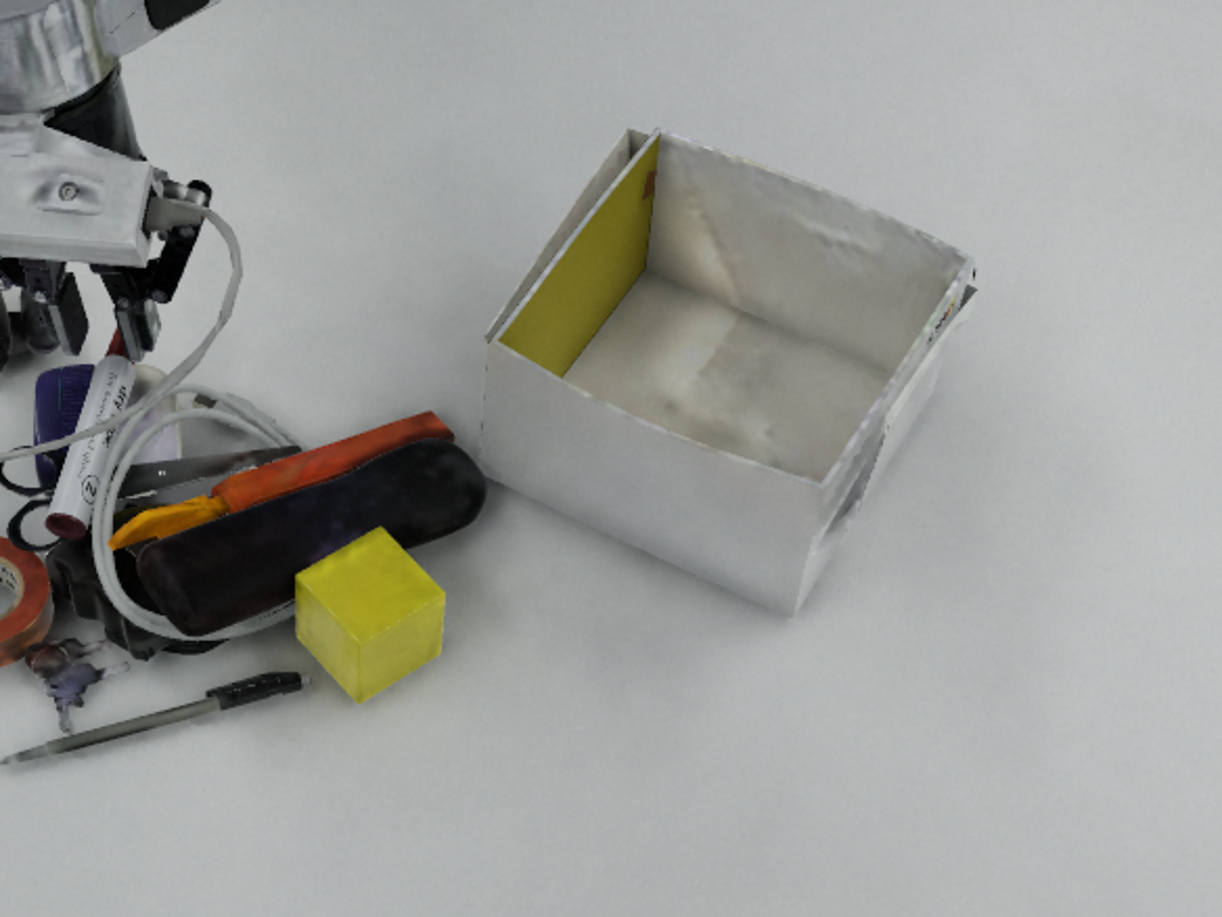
Query: Looking at the white open box, how wide is it?
[a] 1.712 m [b] 0.205 m [c] 0.415 m [d] 0.843 m
Result: [b] 0.205 m
Query: How far off is the coiled white cable at [208, 400] from the scissors at [145, 476]?
[a] 0.130 m [b] 0.079 m
Result: [b] 0.079 m
